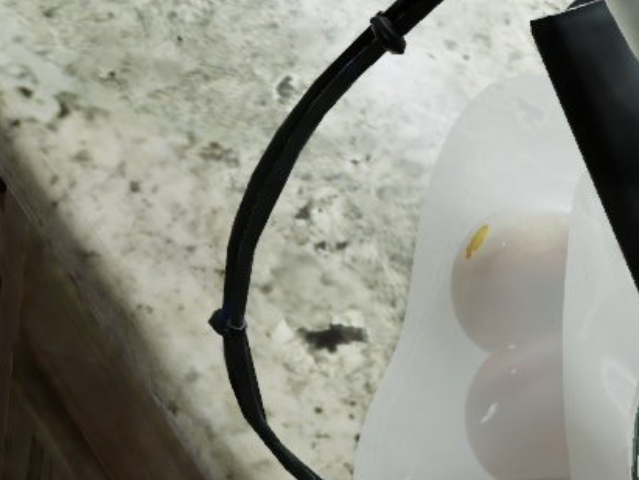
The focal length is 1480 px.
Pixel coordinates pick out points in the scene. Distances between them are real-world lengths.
**Any idea how far the point at (x=170, y=151) is from the point at (x=571, y=92)?**
It's about 10.0 inches.

**From this vantage point, how far off is the point at (x=571, y=92)?**
That's 20.4 inches.

**The point at (x=552, y=55) is how far from the camera?**
Roughly 20.8 inches.

